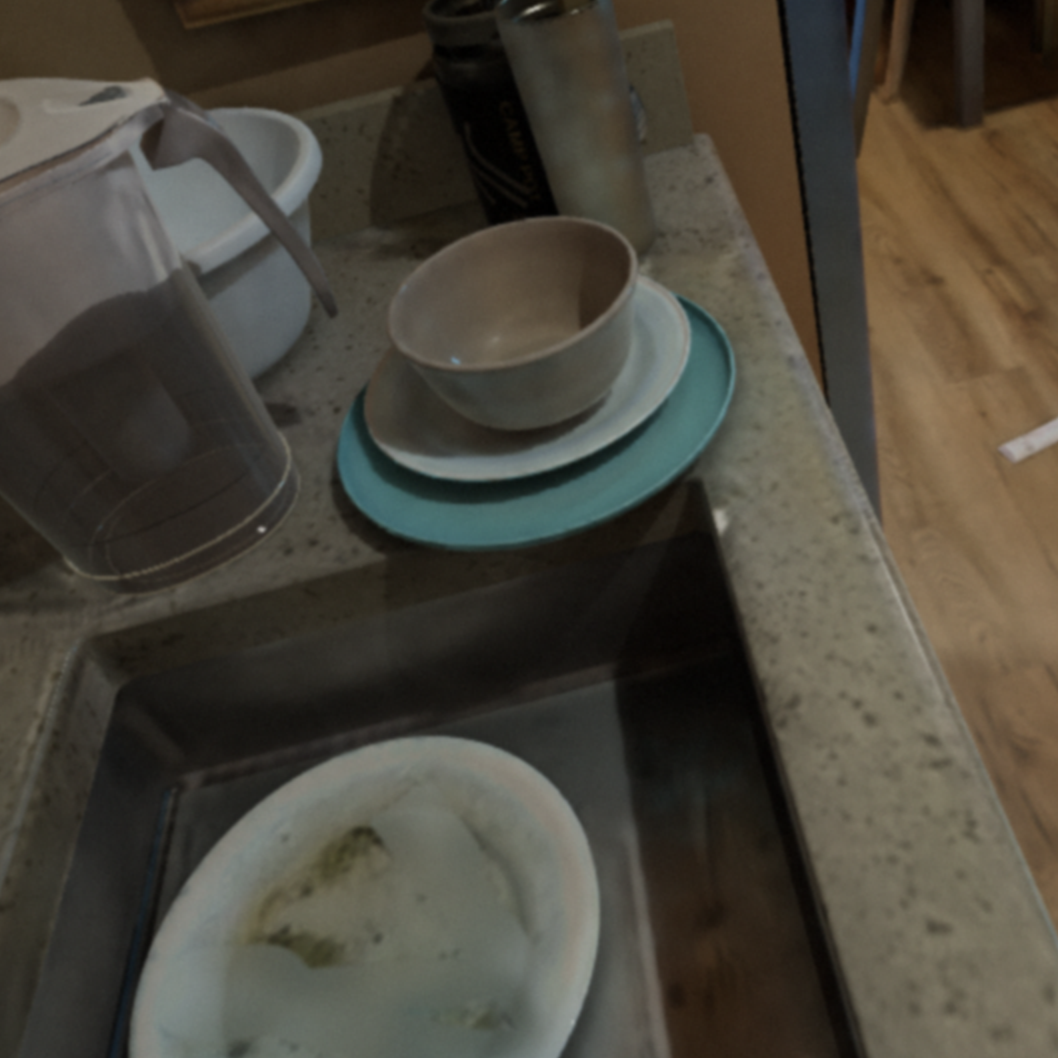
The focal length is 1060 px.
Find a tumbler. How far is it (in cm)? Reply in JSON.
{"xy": [585, 137], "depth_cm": 74.8}
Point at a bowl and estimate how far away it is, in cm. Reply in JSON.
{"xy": [557, 303], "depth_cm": 73.9}
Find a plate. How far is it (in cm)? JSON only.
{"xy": [361, 911], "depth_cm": 64.0}
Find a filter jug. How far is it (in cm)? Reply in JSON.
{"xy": [191, 467], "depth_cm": 61.2}
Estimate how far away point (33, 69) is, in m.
0.841
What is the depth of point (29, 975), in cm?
52.7
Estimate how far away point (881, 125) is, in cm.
274.1
